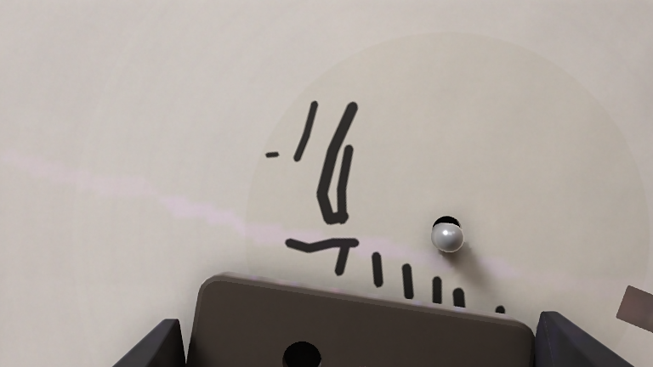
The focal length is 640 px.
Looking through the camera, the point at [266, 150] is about 15.8 cm away.
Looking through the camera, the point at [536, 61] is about 15.9 cm away.
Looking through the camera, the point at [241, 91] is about 15.8 cm away.
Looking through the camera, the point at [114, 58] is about 15.9 cm away.
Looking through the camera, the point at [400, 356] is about 12.8 cm away.
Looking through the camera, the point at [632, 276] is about 15.6 cm away.
